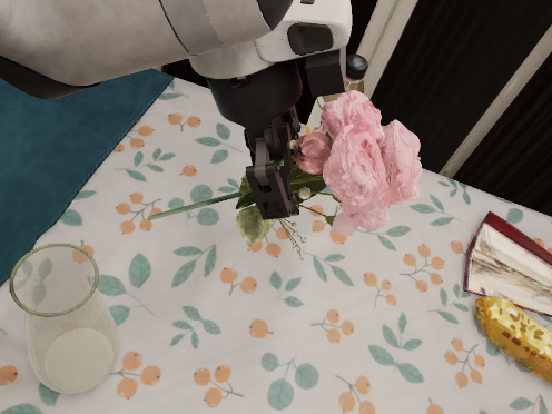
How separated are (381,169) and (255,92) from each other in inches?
4.86

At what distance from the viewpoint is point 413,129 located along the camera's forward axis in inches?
51.40

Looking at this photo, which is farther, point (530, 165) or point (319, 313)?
point (530, 165)

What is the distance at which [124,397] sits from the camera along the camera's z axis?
565 millimetres

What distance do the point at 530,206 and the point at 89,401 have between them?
1.29 meters

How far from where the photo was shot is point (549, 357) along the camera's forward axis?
66.6 centimetres

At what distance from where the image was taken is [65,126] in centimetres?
75.8

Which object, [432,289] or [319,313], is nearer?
[319,313]

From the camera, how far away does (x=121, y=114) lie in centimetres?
79.4

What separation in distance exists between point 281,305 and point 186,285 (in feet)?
0.41

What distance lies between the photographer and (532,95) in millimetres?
1333

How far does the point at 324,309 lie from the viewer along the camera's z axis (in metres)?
0.67

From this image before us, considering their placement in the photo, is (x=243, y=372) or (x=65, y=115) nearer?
(x=243, y=372)

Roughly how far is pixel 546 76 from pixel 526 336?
2.858 feet

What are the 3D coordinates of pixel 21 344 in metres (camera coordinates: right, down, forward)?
(-0.283, 0.153, 0.576)

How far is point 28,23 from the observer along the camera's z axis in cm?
24.2

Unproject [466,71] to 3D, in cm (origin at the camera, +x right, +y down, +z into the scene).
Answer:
(45.7, -32.4, 119.2)
